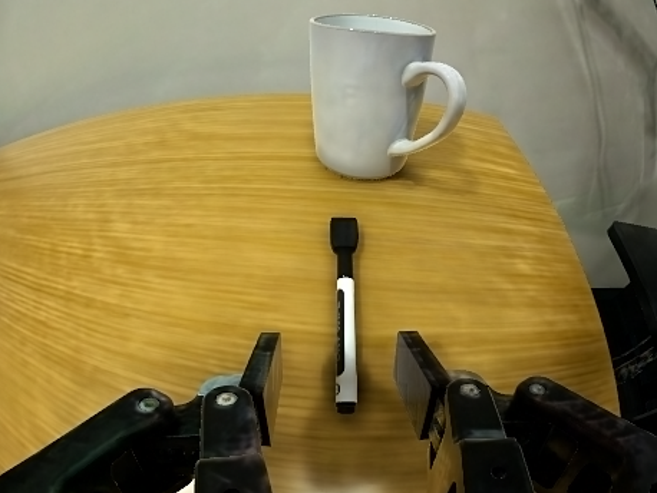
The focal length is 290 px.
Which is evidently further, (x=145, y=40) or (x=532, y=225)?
(x=145, y=40)

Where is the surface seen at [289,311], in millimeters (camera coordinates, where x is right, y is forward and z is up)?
(-22, 164, -37)

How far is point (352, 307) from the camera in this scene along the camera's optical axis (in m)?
0.155

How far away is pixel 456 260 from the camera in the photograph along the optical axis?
0.188m

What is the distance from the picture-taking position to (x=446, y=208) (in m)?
0.218

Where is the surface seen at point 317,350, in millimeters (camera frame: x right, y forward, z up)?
(-5, 150, -56)

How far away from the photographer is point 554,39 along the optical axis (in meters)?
0.323

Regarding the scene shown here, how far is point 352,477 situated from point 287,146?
0.262 meters

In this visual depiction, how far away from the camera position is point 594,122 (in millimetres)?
425

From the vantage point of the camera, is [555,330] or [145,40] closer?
[555,330]

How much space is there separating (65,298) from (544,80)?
2.470 ft

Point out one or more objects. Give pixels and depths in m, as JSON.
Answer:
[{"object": "white cup", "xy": [356, 123], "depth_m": 0.188}, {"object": "marker", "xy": [349, 327], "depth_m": 0.147}]

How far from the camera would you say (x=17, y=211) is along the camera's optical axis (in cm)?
22.0

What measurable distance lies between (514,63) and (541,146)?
214mm

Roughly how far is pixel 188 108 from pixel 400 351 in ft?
1.272

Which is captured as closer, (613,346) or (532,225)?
(532,225)

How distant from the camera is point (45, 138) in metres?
0.341

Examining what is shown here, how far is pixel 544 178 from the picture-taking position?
57.1cm
